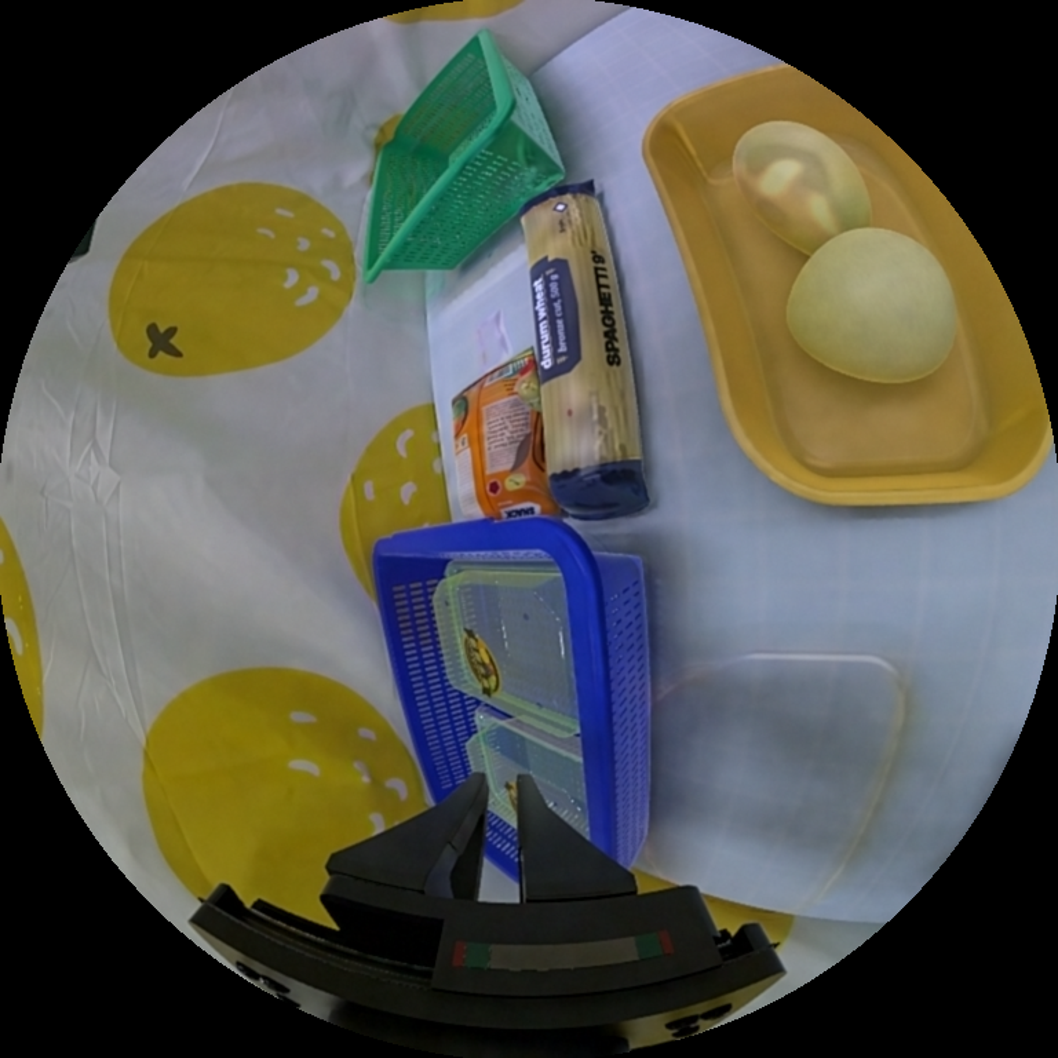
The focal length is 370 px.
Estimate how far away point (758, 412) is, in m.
0.147
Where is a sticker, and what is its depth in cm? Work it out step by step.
Location: (484, 668)
Opposite edges: (463, 626), (497, 694)
Apparent span = √((497 - 463)² + (694 - 626)²) = 76 px
Actual span ≈ 5.9 cm
Depth = focal length · actual span / apparent span = 370 · 5.9 / 76 = 28.7 cm
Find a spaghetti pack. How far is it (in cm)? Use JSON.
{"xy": [572, 214], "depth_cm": 19.8}
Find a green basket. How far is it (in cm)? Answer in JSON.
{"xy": [529, 150], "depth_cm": 18.7}
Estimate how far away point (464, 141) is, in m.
0.317
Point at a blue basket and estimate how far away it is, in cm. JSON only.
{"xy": [626, 739], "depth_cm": 20.2}
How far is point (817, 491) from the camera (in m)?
0.108
